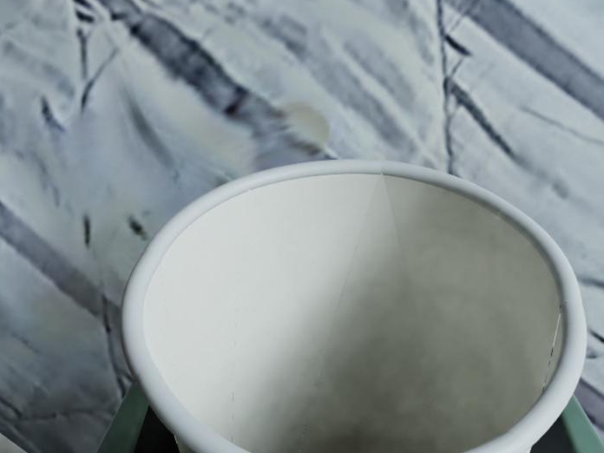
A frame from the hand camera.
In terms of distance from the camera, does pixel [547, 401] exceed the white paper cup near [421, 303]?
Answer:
No
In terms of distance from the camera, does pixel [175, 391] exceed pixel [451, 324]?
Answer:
No
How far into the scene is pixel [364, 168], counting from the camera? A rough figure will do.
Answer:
6in
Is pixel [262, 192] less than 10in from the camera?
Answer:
Yes
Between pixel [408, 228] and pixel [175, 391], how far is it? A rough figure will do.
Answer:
2in
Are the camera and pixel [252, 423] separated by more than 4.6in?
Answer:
Yes
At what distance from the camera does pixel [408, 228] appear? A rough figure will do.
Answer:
6in
